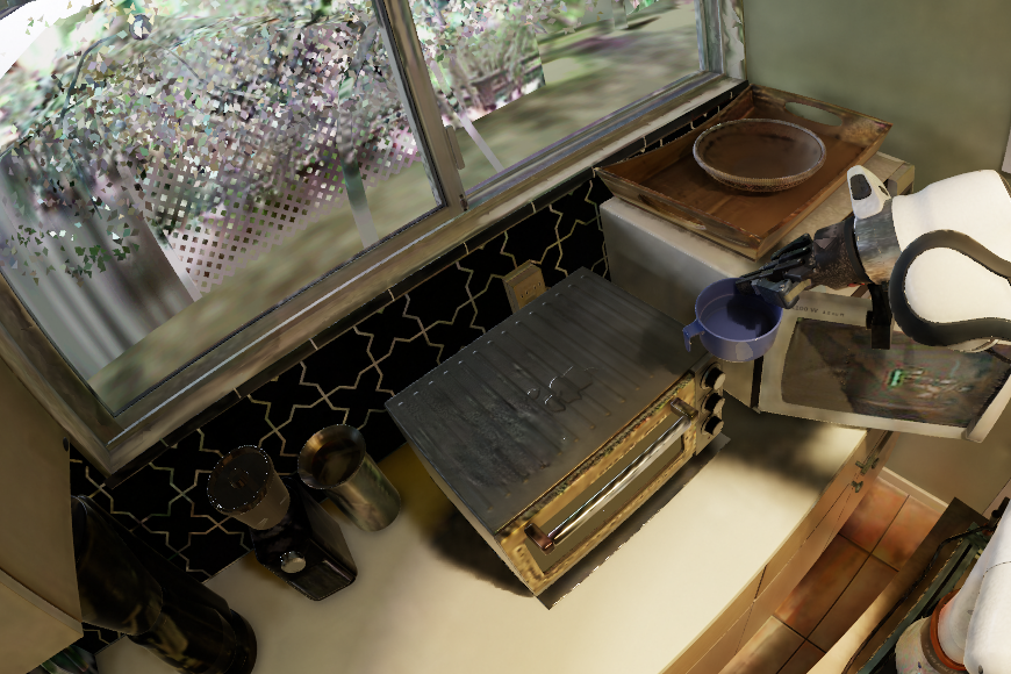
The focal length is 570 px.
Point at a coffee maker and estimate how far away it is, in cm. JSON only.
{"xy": [163, 600], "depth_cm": 58.1}
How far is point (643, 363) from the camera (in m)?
0.80
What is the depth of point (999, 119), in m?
0.90
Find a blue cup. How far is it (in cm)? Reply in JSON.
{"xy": [753, 323], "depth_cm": 67.4}
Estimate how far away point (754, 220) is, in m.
0.93
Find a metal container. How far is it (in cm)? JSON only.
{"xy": [361, 488], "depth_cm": 83.1}
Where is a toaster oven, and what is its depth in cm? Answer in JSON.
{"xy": [597, 403], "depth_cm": 75.2}
